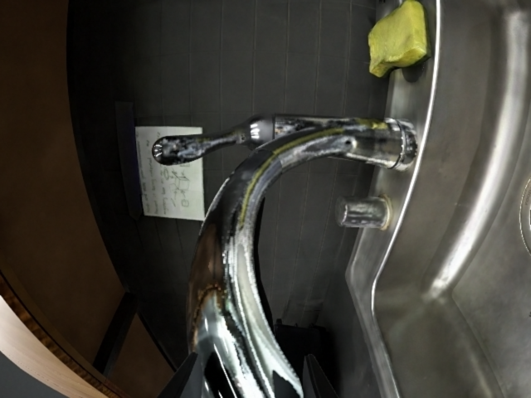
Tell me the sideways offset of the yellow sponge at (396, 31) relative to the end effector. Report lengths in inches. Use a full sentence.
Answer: Seen from the wrist camera, the yellow sponge at (396, 31) is offset from the fingertips by 5.8 in to the right.
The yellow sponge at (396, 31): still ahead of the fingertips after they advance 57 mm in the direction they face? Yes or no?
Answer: yes
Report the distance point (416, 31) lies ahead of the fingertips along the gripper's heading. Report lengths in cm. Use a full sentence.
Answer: The gripper's remaining advance to be level with point (416, 31) is 11.1 cm.
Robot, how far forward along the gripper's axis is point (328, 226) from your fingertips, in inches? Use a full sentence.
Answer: The axial distance from the jaws to point (328, 226) is 15.2 in.
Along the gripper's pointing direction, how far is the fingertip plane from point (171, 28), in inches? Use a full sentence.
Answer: Looking down the gripper's axis, the fingertips are behind point (171, 28) by 9.3 in.
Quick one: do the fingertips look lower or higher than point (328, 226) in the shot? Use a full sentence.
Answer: The fingertips are lower in the shot.
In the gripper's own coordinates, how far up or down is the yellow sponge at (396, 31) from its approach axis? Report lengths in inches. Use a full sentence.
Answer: The up/down move of the end effector in its own frame that lines it up with the yellow sponge at (396, 31) is 9.2 in up.
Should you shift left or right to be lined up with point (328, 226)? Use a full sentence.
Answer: To line up with point (328, 226), the gripper must shift right.
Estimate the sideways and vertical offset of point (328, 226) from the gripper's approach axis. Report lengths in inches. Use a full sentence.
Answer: The in-plane displacement from the gripper axis to point (328, 226) amounts to 5.0 in to the right and 0.8 in down.
